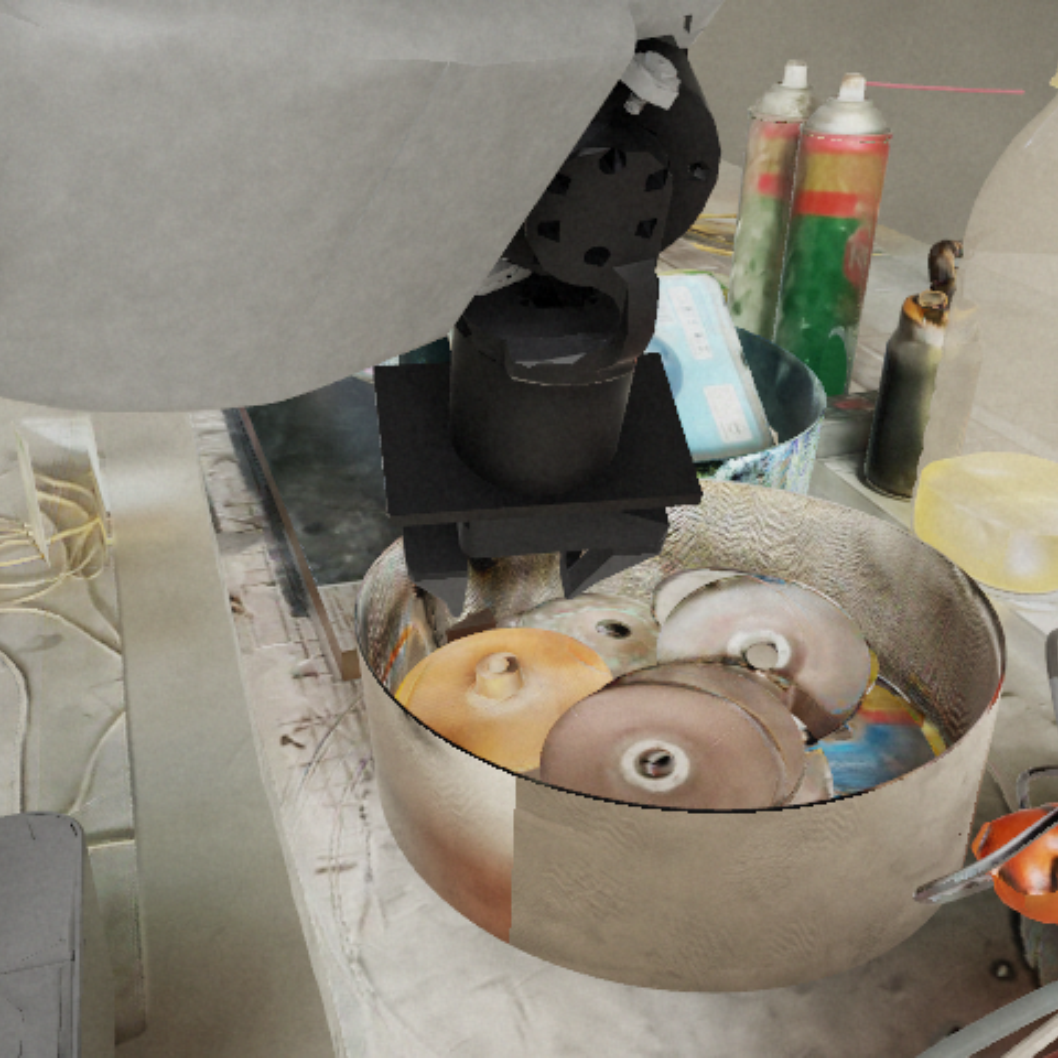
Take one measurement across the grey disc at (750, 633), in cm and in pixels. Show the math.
Real span ~ 10.1 cm
Opposite edges: (681, 601), (868, 689)
Apparent span = sqrt((868 - 681)**2 + (689 - 601)**2) = 207 px
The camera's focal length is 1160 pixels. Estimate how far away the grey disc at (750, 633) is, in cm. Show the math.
Distance = focal length * real span / apparent span = 1160 * 10.1 / 207 = 56.6 cm
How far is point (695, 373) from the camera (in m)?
0.787
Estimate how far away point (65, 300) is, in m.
0.178
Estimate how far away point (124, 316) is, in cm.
18.7
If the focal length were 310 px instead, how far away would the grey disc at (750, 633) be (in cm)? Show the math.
Distance = focal length * real span / apparent span = 310 * 10.1 / 207 = 15.1 cm
